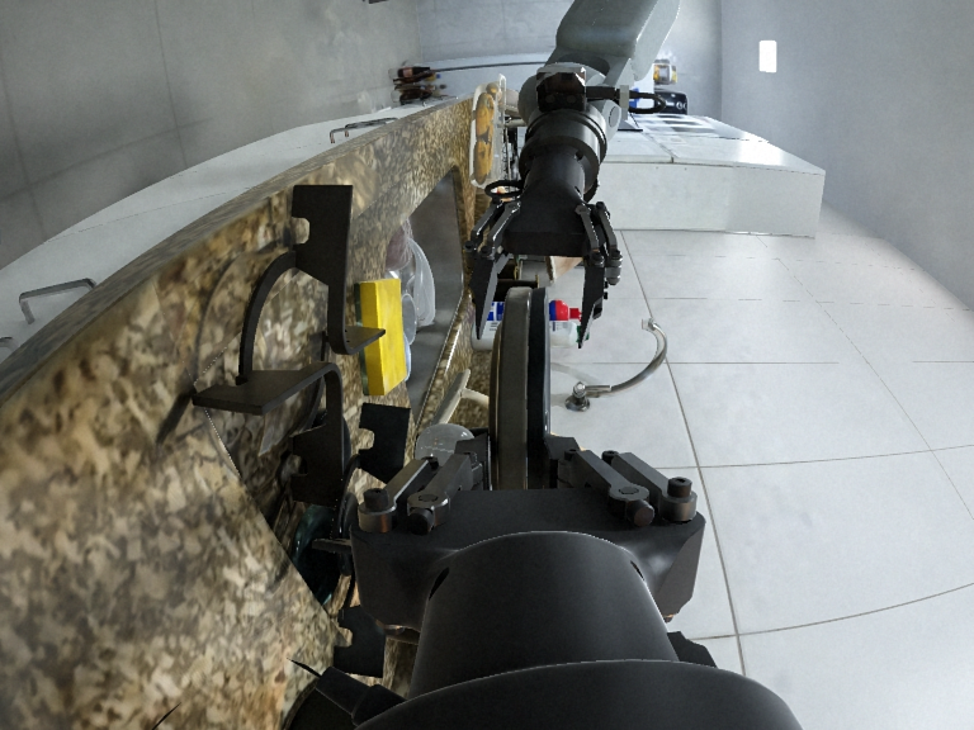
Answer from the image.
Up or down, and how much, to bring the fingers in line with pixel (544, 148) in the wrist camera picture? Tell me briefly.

189 millimeters up relative to the gripper axis.

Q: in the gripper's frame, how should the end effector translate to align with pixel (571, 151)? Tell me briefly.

55 millimeters right and 186 millimeters up.

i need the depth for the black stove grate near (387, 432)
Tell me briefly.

About 398 millimeters from the camera.

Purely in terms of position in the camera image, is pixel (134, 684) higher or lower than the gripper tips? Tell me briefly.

Pixel (134, 684) is lower in the camera image.

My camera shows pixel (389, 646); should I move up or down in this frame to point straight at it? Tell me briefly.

Nudge it down.

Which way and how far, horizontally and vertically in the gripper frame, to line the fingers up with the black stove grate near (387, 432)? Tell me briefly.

It's 96 millimeters left and 46 millimeters down.

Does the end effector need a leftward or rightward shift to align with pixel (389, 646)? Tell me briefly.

Left!

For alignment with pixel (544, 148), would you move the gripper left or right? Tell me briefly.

Right!

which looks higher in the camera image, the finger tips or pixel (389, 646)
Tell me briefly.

The finger tips are higher in the camera image.

